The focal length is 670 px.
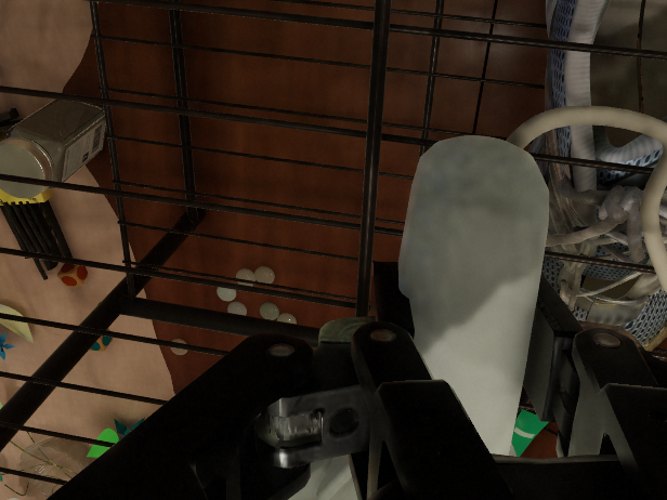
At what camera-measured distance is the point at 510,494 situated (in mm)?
79

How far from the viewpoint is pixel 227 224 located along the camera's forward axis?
0.598m

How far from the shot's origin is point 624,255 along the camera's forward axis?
0.281 metres

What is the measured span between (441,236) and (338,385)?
0.123ft

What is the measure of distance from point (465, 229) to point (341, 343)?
33mm

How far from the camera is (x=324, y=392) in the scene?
0.118m

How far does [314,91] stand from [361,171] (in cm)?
15.9

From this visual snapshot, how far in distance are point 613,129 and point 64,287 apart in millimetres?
552

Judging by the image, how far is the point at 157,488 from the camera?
86 millimetres

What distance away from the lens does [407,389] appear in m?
0.100

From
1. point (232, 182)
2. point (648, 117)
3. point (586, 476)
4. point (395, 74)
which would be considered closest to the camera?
point (586, 476)

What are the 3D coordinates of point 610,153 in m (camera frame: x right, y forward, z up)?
(0.098, 0.234, 0.034)

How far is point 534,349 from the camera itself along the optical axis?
0.146m

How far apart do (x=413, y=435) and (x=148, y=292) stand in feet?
1.977

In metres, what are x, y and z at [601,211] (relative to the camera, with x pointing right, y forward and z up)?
(0.094, 0.233, 0.014)

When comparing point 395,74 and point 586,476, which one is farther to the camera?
point 395,74

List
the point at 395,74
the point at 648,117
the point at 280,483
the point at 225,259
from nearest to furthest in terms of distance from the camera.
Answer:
the point at 280,483 < the point at 648,117 < the point at 395,74 < the point at 225,259

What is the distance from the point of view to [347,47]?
492mm

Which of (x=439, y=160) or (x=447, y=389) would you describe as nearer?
(x=447, y=389)

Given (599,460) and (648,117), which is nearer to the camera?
(599,460)

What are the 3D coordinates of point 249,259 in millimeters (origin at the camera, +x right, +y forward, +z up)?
(-76, 612, -8)

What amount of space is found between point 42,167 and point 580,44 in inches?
16.45

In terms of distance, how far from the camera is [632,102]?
0.991 ft
